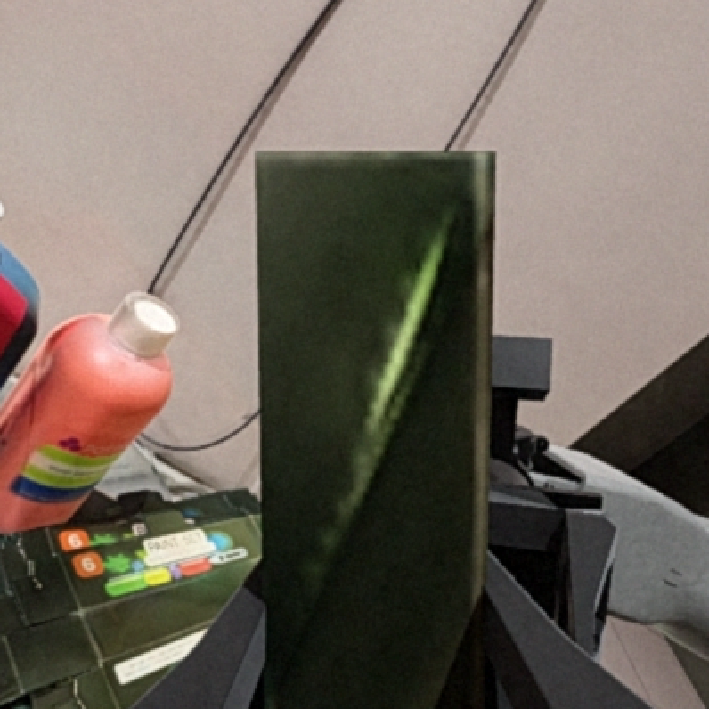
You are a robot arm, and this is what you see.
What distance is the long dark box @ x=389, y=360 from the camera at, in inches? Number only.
3.2
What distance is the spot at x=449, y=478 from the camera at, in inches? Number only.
3.2
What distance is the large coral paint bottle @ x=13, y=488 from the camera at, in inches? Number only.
13.2
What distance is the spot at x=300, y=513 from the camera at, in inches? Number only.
3.2
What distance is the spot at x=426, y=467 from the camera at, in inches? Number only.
3.2
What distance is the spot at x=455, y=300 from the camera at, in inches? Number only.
3.2
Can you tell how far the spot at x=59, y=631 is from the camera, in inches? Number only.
11.8
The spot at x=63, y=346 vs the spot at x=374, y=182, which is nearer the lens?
spot at x=374, y=182
